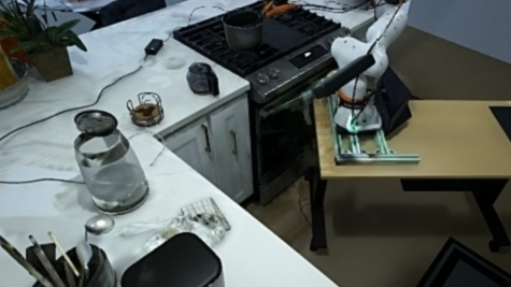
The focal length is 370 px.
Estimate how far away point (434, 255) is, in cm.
209.9
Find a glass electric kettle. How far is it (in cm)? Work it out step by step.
Pixel: (112, 191)
Endpoints: (83, 110), (128, 207)
Span in the image = sqrt((128 - 83)**2 + (207 - 110)**2) = 107 px
Real span ~ 30.9 cm
Distance = focal length * real span / span in the image = 370 * 30.9 / 107 = 106.9 cm
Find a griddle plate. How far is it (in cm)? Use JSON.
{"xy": [272, 29], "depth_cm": 198.5}
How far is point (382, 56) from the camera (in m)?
1.41
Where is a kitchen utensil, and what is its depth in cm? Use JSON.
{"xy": [50, 270], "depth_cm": 78.7}
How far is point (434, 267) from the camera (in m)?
2.04
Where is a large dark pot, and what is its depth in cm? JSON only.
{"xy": [239, 38], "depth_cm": 164.7}
